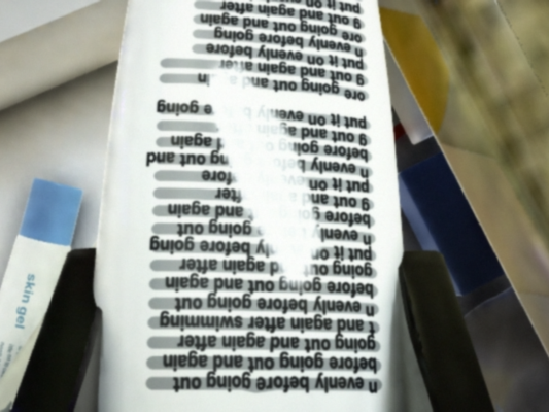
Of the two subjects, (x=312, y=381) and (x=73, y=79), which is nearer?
(x=312, y=381)

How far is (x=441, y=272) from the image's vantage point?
8.8cm

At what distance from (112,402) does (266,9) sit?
0.181 feet

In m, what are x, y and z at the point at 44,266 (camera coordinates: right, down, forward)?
(-0.074, 0.019, 0.216)

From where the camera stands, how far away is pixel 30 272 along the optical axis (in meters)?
0.215

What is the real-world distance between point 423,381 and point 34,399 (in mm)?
41

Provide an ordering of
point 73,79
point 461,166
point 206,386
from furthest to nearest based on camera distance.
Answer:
point 73,79 → point 461,166 → point 206,386

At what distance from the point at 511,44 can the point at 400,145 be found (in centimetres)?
12.2

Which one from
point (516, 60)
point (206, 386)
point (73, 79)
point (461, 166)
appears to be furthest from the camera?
point (73, 79)

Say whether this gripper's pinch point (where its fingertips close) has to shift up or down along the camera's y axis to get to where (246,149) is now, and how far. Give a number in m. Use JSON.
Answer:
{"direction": "up", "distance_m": 0.020}

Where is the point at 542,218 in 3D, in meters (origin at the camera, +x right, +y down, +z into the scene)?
(0.052, 0.003, 0.133)

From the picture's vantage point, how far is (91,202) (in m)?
0.234

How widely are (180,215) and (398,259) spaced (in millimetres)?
29

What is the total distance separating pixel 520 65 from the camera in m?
0.129

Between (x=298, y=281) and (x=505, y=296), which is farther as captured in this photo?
(x=505, y=296)

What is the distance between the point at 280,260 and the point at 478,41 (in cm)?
7.2

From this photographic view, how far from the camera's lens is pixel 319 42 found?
94mm

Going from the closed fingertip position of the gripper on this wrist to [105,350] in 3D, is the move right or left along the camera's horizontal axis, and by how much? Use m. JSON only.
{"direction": "left", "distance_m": 0.017}

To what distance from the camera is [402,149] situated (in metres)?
0.251

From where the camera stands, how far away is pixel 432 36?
0.453 feet

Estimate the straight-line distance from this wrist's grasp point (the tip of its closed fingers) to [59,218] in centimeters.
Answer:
13.5

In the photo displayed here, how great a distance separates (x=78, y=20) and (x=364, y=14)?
12.4cm

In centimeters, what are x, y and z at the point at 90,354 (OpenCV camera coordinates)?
(-2.1, 1.7, 7.5)

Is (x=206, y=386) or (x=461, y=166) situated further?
(x=461, y=166)

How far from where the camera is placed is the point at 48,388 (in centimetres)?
7.1

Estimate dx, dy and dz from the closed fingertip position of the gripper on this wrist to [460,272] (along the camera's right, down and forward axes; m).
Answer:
(0.067, 0.010, 0.133)

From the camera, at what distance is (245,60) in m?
0.091
